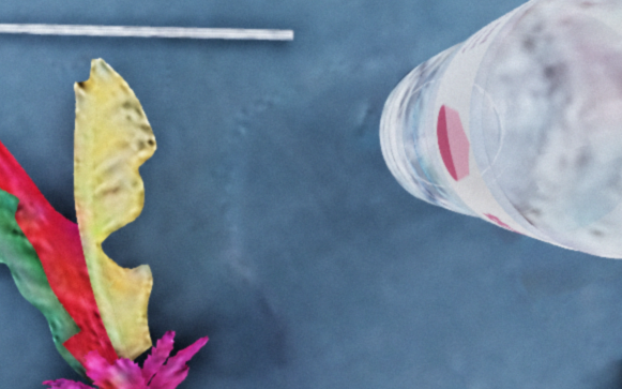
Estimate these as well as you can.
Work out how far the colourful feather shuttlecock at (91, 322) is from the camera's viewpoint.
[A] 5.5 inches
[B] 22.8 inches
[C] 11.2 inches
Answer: [C] 11.2 inches
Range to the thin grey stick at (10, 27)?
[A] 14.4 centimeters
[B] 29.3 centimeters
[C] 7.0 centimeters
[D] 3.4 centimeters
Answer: [B] 29.3 centimeters
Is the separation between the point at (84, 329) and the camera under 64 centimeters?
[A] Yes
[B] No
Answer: [A] Yes
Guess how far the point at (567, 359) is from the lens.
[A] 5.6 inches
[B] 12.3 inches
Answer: [B] 12.3 inches
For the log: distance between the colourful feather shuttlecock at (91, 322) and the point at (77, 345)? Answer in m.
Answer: 0.013 meters
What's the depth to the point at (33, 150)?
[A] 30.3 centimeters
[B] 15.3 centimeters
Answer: [A] 30.3 centimeters
